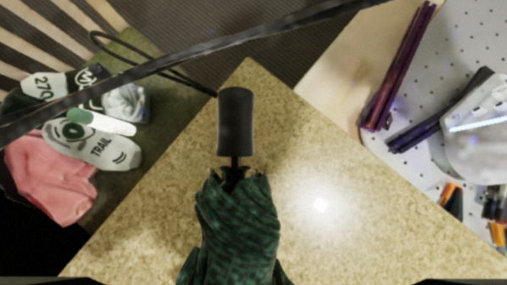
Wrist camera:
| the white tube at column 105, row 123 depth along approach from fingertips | 0.187 m |
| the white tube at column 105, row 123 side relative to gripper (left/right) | Left |
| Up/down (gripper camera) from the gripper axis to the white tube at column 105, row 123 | Up |
